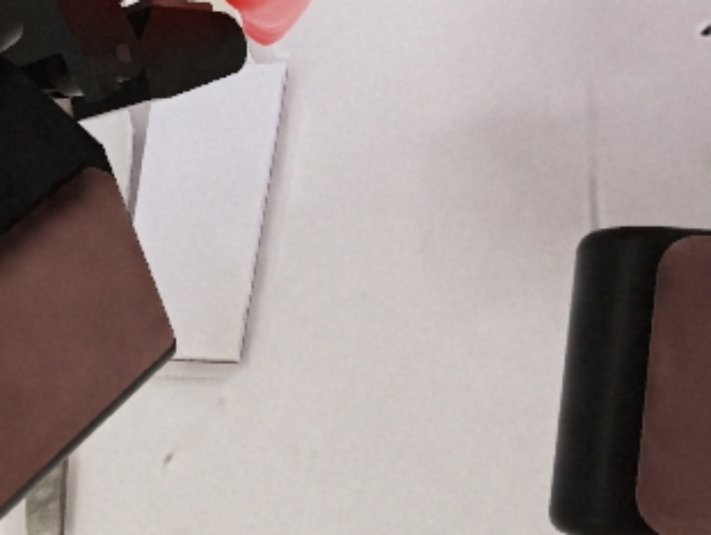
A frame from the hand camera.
- excess range of point (332, 76) relative to point (604, 430) (centimeters): 35.1
- point (417, 369) z-depth (centimeters): 41.0
- point (492, 435) camera distance (centimeters): 39.7
- depth to point (488, 353) (centimeters): 40.4
- point (693, 170) range from camera (centimeters): 39.8
- point (424, 1) depth (from camera) (centimeters): 44.2
- real distance point (424, 1) to point (604, 430) (centimeters): 36.3
- point (488, 353) to point (417, 369) straight line (centimeters): 2.4
